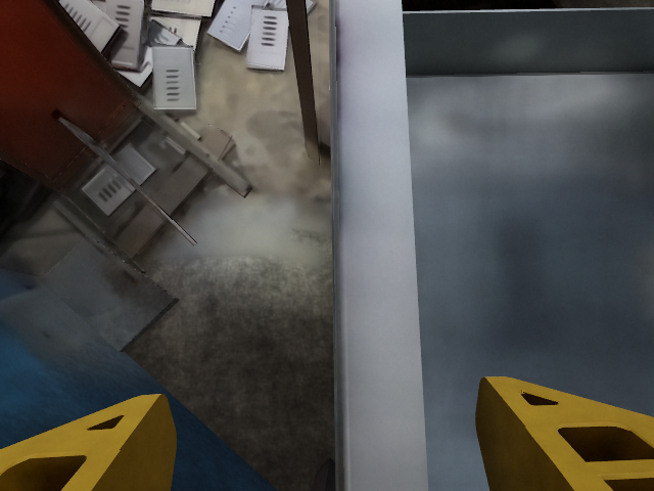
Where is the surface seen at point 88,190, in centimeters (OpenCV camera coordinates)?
(-53.8, -12.3, 108.1)

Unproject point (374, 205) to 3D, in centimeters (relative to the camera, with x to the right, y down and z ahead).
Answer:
(0.8, -0.7, 7.7)

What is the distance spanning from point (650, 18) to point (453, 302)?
11.2cm

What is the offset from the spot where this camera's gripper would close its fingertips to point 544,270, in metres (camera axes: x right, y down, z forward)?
(0.077, -0.022, 0.073)

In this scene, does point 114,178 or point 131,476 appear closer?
point 131,476

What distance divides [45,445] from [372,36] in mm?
85

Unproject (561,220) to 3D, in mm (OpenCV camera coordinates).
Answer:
(84, -9, 172)

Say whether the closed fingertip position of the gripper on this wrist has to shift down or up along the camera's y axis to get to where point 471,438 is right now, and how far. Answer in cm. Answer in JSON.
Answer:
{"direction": "down", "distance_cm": 3.2}

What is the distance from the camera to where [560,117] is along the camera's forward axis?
0.181m

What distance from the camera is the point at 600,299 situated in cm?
16.6

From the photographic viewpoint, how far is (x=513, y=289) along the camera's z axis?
0.167 metres

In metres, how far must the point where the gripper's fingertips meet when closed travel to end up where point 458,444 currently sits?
0.081

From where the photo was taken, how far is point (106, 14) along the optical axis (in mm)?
1074

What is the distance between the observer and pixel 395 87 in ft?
0.270

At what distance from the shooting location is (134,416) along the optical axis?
0.081m

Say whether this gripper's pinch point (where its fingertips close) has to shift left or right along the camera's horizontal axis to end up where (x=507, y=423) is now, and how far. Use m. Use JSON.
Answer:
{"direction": "right", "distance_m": 0.030}

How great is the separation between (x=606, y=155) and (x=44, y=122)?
1.016m

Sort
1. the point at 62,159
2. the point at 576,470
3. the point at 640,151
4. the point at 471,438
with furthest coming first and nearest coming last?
the point at 62,159
the point at 640,151
the point at 471,438
the point at 576,470

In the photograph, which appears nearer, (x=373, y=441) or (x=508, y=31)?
(x=373, y=441)

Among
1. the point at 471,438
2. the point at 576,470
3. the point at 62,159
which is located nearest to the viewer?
the point at 576,470

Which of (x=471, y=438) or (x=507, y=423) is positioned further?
(x=471, y=438)

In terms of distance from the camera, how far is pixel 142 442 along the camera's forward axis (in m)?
0.080

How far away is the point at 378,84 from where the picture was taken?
82 millimetres

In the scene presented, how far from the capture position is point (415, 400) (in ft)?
0.232

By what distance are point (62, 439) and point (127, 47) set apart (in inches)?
47.16

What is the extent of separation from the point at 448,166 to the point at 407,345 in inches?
4.66

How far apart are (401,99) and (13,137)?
40.27 inches
